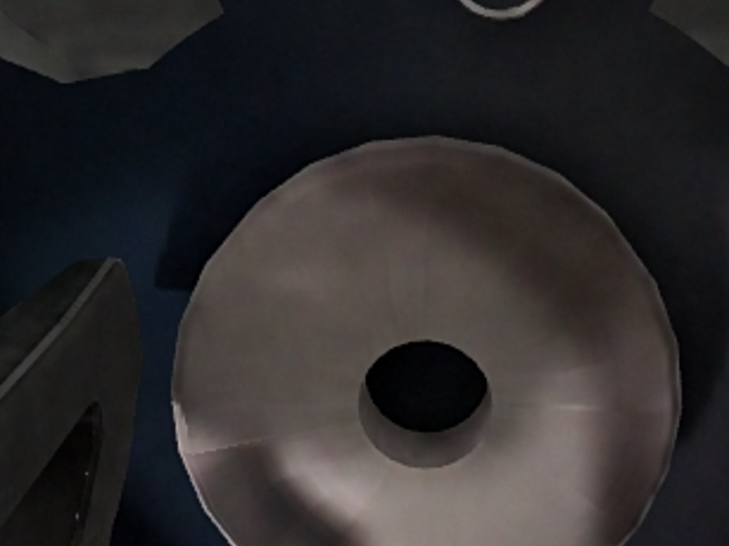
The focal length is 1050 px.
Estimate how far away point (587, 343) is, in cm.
10.7
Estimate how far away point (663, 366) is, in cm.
10.8
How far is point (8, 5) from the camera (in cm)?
1.7
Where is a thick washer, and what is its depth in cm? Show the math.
Pixel: (542, 357)
Opposite edges: (223, 531), (629, 245)
Size in pixels = √((629 − 223)² + (531 − 245)²) = 497 px
Physical size ≈ 5.2 cm
Depth = focal length × physical size ÷ size in pixels = 1050 × 5.2 ÷ 497 = 11.0 cm
